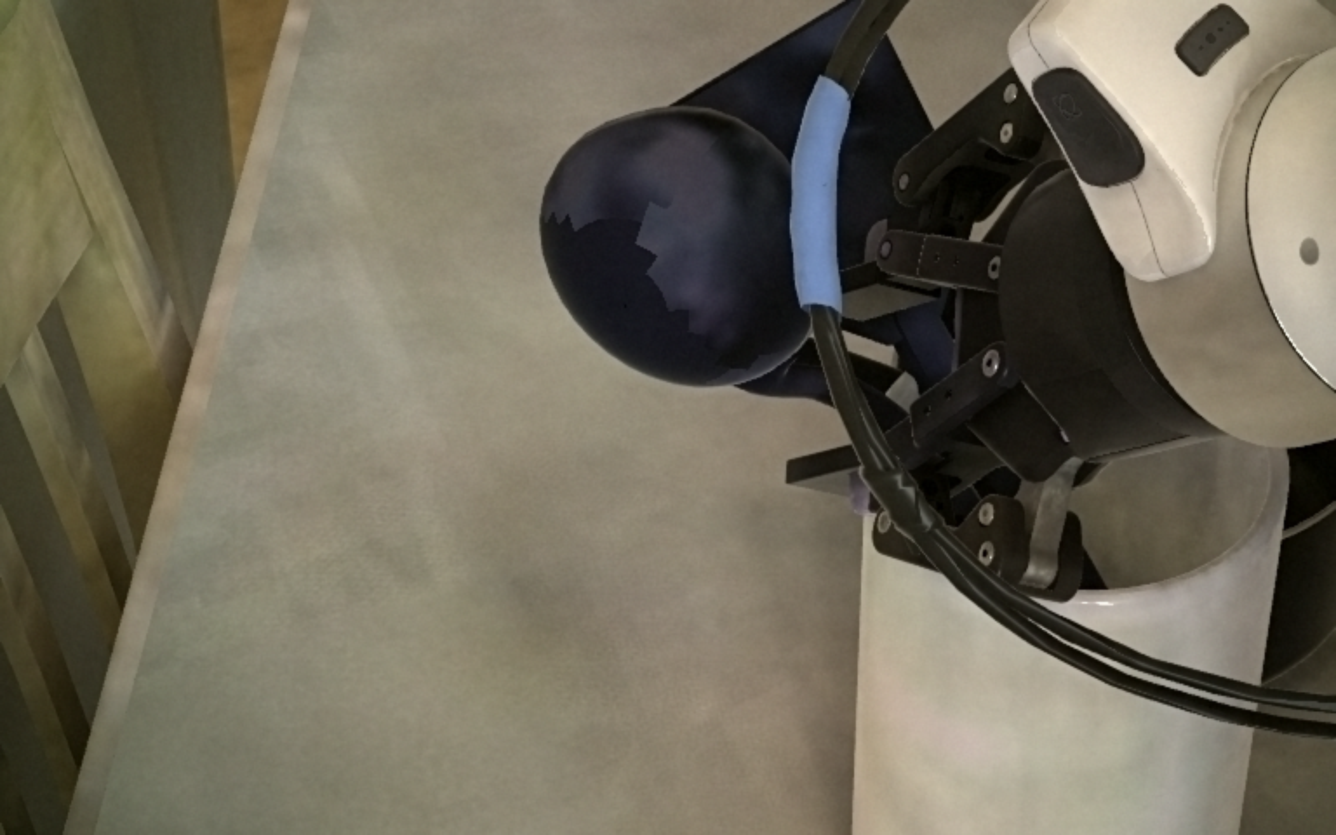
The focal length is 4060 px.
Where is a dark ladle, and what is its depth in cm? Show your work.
Position in the image: (658, 275)
Opposite edges: (648, 109), (698, 387)
Apparent size = √((698 - 648)² + (387 - 109)²) = 282 px
Real size ≈ 7.5 cm
Distance from the camera = focal length · real size / apparent size = 4060 · 7.5 / 282 = 108.0 cm
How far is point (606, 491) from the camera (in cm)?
141.1
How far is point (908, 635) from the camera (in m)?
1.152
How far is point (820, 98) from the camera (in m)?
0.956
